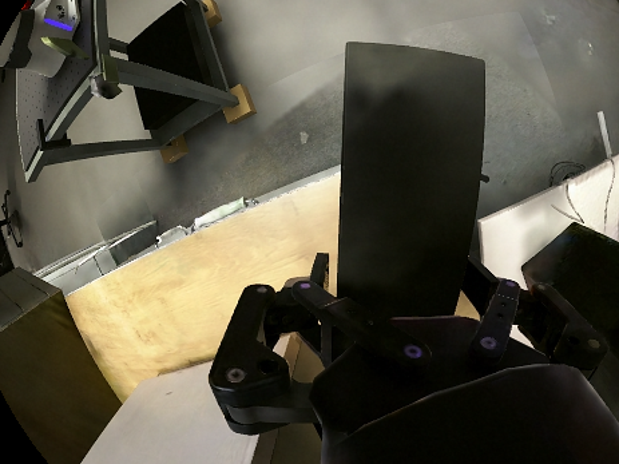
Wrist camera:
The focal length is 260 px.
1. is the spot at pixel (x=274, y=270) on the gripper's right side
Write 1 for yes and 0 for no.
0
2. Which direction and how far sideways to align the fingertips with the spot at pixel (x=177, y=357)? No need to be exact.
Around 33 cm to the left.
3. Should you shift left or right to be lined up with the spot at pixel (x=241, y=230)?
The answer is left.
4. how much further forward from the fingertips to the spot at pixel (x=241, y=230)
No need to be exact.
12 cm forward.
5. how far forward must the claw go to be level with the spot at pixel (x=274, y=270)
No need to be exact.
12 cm forward.
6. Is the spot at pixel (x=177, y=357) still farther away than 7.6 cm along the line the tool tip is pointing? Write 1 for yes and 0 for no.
1
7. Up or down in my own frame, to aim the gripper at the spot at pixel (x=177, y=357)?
Shift down.
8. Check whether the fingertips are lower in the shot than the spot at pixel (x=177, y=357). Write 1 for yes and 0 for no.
0.
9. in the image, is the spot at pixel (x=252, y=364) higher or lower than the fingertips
In the image, the spot at pixel (x=252, y=364) appears lower than the fingertips.
